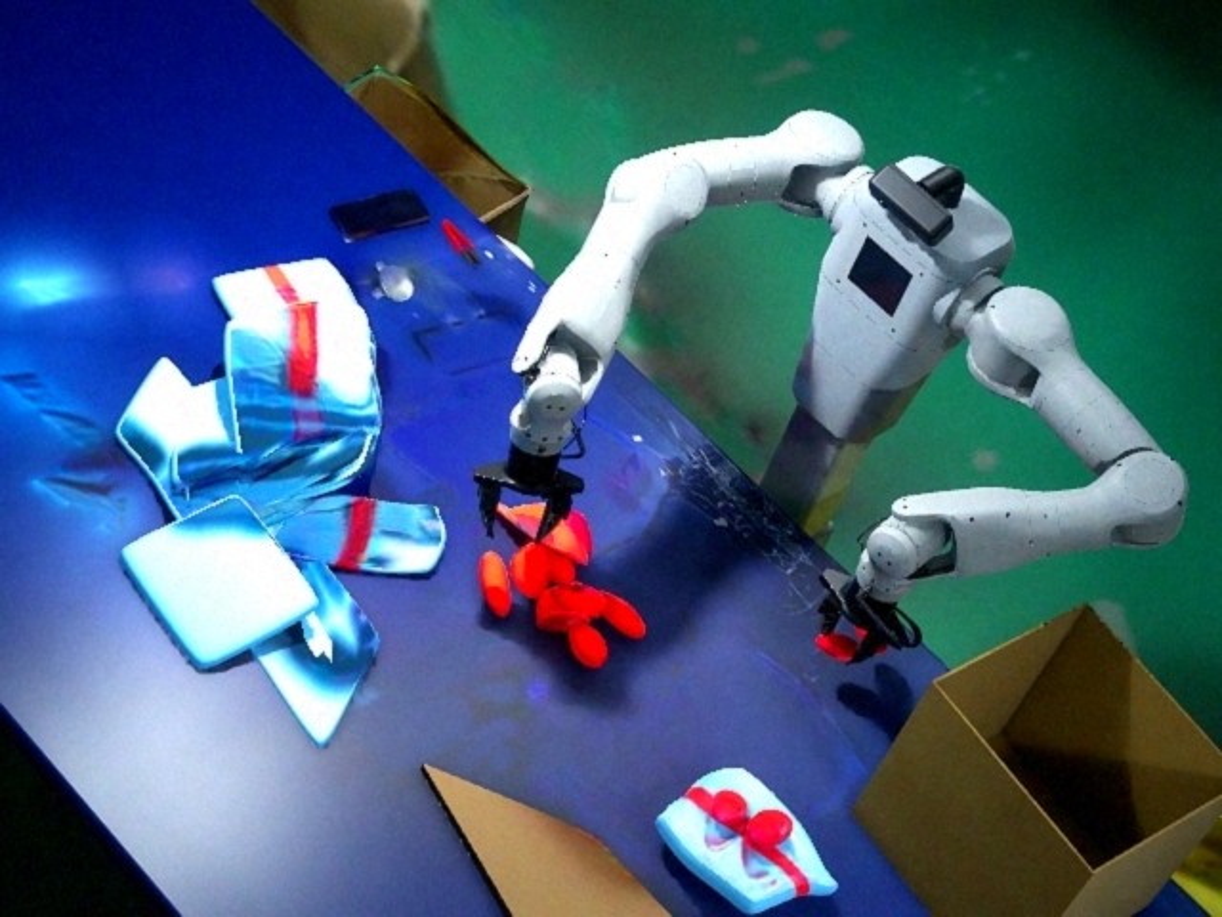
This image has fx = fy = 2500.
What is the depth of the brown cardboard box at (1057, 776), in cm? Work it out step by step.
Real size ≈ 42.5 cm
Edge pixels: (920, 900), (1160, 684)
Size in the image = sqrt((1160 - 920)^2 + (900 - 684)^2) = 323 px
Distance from the camera = focal length * real size / size in the image = 2500 * 42.5 / 323 = 328.9 cm
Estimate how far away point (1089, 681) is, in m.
3.375
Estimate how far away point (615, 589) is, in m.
3.529
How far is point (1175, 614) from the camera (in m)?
4.906
